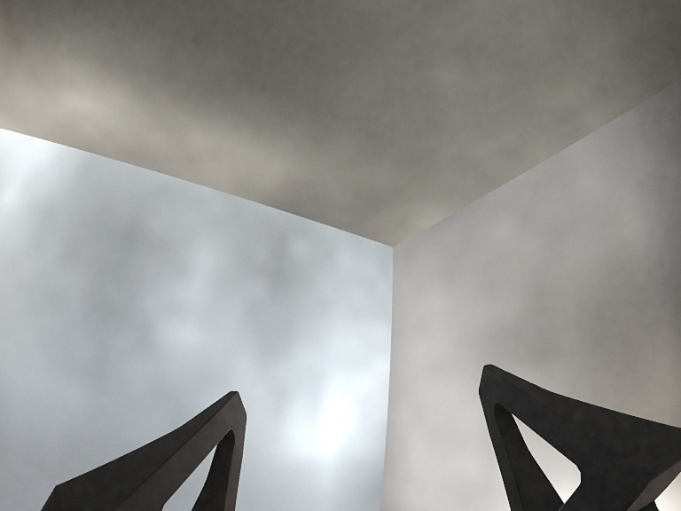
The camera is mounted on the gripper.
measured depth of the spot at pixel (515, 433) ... 8.6 cm.
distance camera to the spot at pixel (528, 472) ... 7.5 cm.
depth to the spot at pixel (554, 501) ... 6.5 cm.
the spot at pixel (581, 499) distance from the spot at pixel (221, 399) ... 10.9 cm.
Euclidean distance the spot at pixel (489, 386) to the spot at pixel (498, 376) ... 0.9 cm.
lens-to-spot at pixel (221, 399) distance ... 9.8 cm.
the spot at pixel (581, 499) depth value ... 4.4 cm.
